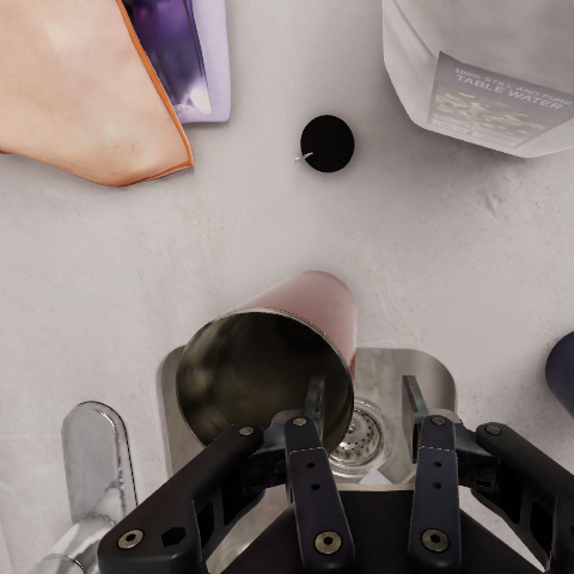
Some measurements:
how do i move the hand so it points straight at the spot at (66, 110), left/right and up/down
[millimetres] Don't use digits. One hundred ninety-two millimetres to the left, then one hundred forty-seven millimetres up
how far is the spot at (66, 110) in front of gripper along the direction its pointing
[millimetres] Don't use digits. One hundred three millimetres
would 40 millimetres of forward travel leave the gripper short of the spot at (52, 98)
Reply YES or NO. YES
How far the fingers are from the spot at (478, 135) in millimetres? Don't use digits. One hundred sixty-three millimetres
